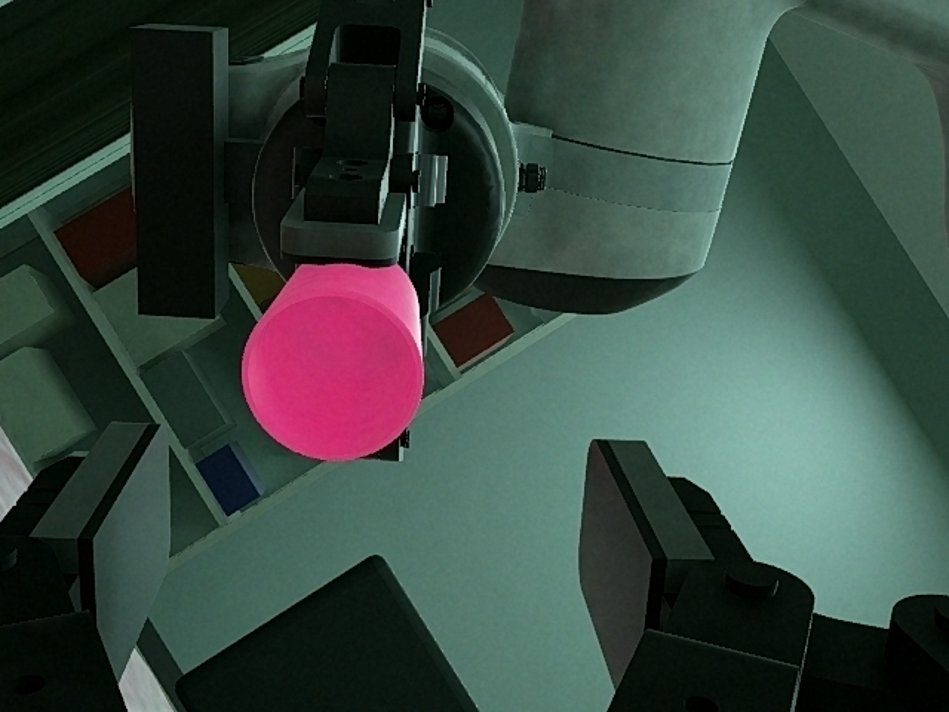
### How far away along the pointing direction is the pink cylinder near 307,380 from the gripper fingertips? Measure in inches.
2.8 inches

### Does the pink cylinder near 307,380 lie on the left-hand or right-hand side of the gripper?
Left

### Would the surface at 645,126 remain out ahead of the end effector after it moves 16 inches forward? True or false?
False

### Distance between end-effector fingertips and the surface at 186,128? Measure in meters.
0.227 meters

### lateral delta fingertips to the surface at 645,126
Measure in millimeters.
Right: 94 millimeters

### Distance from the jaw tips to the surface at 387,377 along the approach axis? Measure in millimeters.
72 millimeters

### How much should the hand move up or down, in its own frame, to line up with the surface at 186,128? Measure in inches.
Up: 1.1 inches

